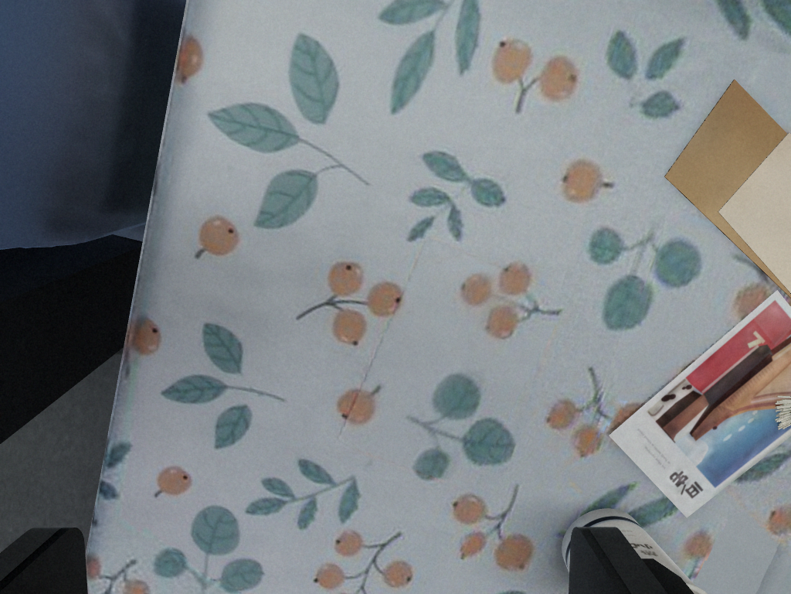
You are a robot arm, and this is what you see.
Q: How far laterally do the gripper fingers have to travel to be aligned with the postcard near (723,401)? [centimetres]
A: In the left-right direction, the postcard near (723,401) is displaced from the claw by 23.0 cm right.
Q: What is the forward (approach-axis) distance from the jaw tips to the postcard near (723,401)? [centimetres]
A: Looking down the gripper's axis, the fingertips are behind the postcard near (723,401) by 26.7 cm.
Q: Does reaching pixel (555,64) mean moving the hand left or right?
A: In this image, pixel (555,64) sits on the gripper's right.
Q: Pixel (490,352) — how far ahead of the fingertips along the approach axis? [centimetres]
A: The gripper's remaining advance to be level with pixel (490,352) is 25.5 cm.
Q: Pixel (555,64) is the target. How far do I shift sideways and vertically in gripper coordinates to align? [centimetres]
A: The in-plane displacement from the gripper axis to pixel (555,64) amounts to 10.3 cm right and 15.5 cm up.
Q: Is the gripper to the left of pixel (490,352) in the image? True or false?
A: true
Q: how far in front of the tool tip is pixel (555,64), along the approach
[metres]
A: The approach-axis offset between the TCP and pixel (555,64) is 0.235 m.
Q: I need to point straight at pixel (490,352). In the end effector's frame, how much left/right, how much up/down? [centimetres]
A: To line the gripper up with pixel (490,352) in its own frame, it should move 7.2 cm right and 1.6 cm down.
